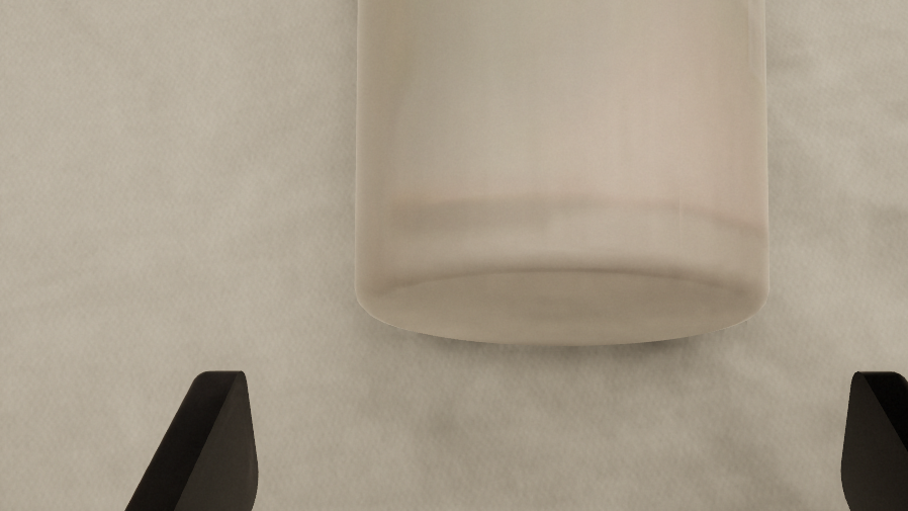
the spot at (106, 400) horizontal side vs hand: left
gripper approach distance the spot at (565, 496) (centimeters): 5.0
forward reach from fingertips to the spot at (106, 400) (centimeters): 6.4
the spot at (565, 496) height off gripper centerline, wrist view (centimeters; positive means up): -6.7
the spot at (565, 496) lateral position vs fingertips (centimeters; positive means right): 0.6
